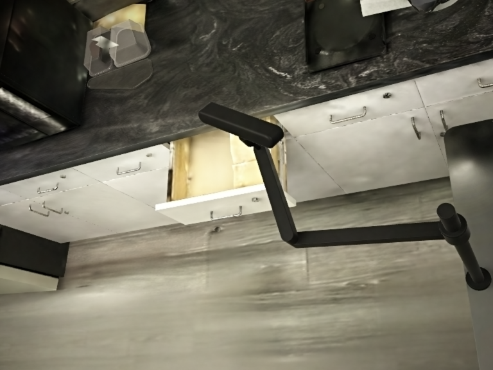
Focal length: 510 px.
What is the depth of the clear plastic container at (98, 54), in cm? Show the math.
True size ≈ 24.2 cm
Edge pixels: (84, 56), (146, 33)
Apparent size = sqrt((146 - 84)^2 + (56 - 33)^2) = 66 px
Depth = focal length * true size / apparent size = 510 * 24.2 / 66 = 187.0 cm
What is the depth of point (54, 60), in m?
1.718
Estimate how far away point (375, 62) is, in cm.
130.3
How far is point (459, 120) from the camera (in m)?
1.494
